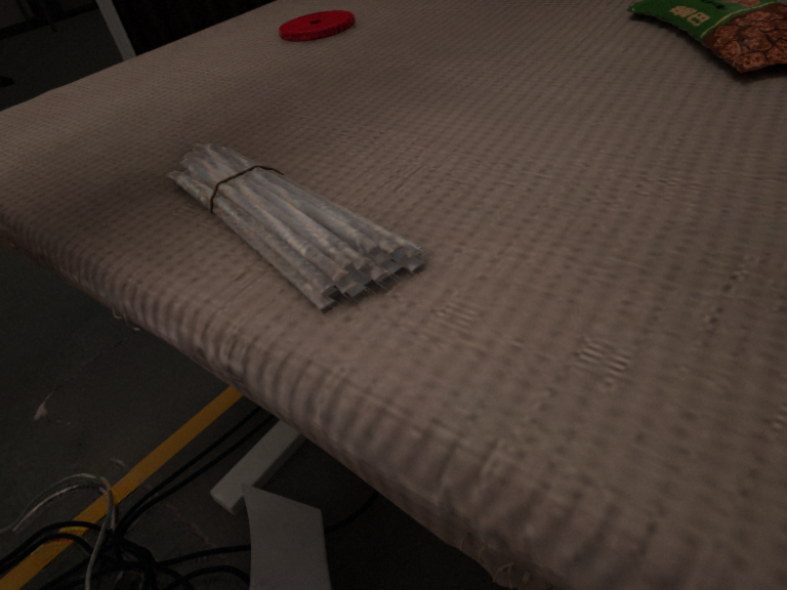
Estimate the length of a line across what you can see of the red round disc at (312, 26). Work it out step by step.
Physical size ≈ 9.7 cm
Edges: (278, 34), (354, 17)
Size in pixels = √((354 − 278)² + (34 − 17)²) = 78 px
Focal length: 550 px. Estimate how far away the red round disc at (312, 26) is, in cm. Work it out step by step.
Depth = focal length × physical size / size in pixels = 550 × 9.7 / 78 = 68.4 cm
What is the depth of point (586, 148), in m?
0.364
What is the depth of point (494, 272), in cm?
27.9
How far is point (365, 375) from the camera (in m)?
0.239
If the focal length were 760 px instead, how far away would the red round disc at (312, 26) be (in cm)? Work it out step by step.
Depth = focal length × physical size / size in pixels = 760 × 9.7 / 78 = 94.5 cm
